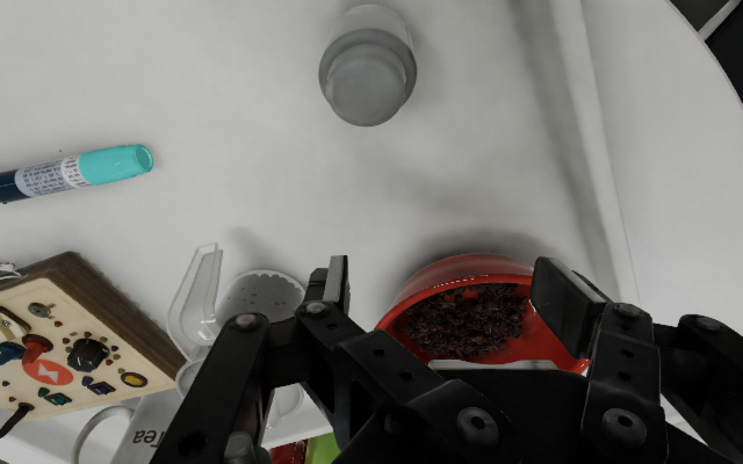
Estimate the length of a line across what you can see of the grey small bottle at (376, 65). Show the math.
Physical size: about 4.1 cm
Endpoints: (319, 65), (416, 65)
Size in the image = 416 - 319 = 97 px
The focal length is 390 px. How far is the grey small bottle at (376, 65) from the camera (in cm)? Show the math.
Depth = focal length * physical size / size in the image = 390 * 4.1 / 97 = 16.5 cm
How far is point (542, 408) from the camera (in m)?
0.08
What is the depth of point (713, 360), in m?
0.10
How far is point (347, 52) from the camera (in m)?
0.15
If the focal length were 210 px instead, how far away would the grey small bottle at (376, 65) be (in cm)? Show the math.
Depth = focal length * physical size / size in the image = 210 * 4.1 / 97 = 8.9 cm
